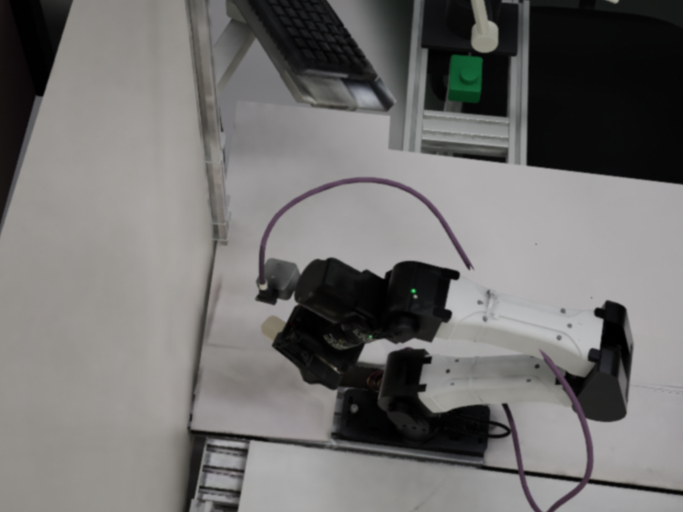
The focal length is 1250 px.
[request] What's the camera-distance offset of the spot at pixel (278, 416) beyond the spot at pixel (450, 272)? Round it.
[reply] Approx. 0.3 m.
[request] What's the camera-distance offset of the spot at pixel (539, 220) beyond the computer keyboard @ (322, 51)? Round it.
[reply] Approx. 0.3 m.
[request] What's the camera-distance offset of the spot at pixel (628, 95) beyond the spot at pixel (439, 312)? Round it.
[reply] Approx. 1.0 m.
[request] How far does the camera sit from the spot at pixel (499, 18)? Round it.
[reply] Approx. 2.1 m.
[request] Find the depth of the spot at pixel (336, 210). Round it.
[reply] Approx. 1.9 m.
